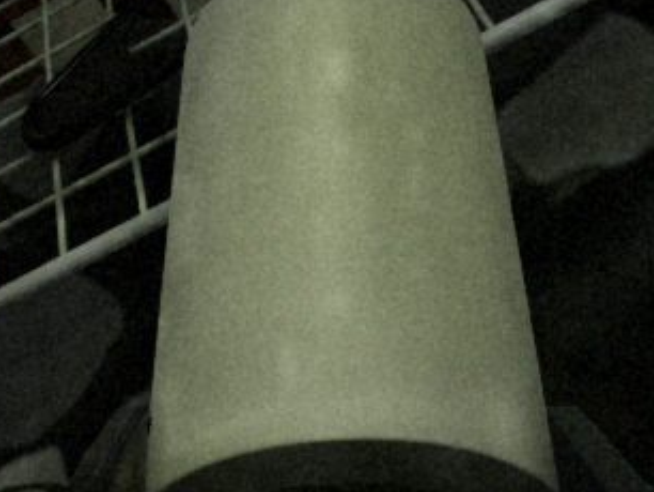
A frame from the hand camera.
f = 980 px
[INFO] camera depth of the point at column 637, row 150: 16 inches
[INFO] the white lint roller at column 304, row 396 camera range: 5 inches
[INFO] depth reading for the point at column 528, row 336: 6 inches
